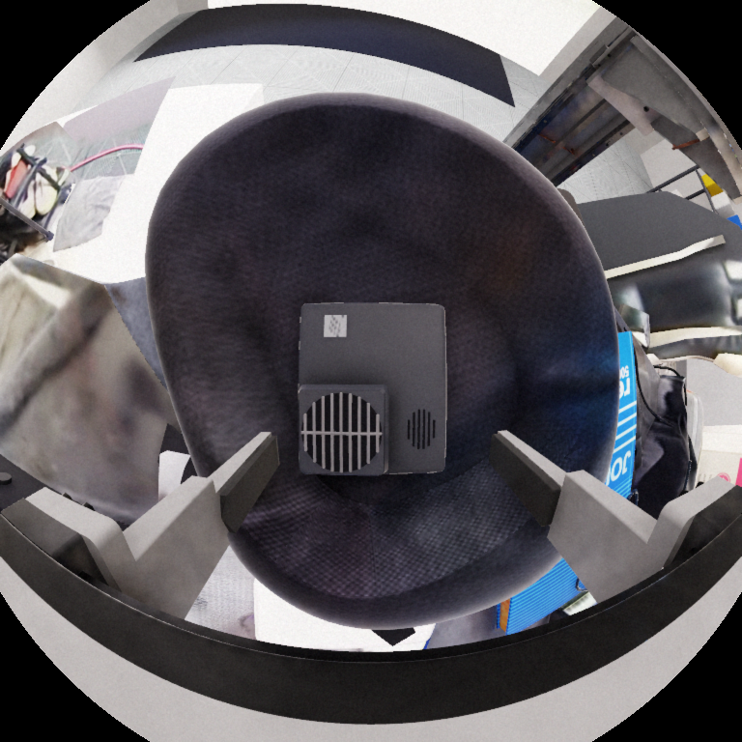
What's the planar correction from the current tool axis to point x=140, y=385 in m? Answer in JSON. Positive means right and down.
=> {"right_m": -0.167, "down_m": -0.012}
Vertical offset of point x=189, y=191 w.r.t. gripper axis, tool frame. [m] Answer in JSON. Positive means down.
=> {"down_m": -0.130}
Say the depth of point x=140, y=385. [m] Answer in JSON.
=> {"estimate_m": 0.165}
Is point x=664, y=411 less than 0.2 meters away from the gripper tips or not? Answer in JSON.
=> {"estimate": false}
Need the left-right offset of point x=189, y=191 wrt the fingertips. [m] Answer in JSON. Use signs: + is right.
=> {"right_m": -0.111}
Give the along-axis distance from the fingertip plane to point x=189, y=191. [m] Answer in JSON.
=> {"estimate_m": 0.040}
